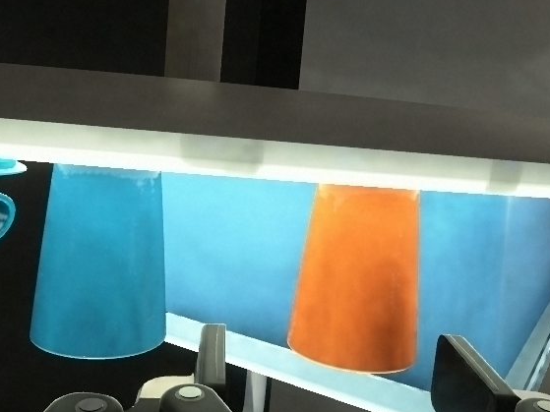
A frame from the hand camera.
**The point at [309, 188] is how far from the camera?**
~274 millimetres

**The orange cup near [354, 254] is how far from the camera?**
~166 millimetres

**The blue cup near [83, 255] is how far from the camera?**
~155 millimetres

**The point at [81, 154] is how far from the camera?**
~130 millimetres

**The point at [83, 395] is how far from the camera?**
~111 millimetres

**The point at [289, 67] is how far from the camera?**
~1567 millimetres

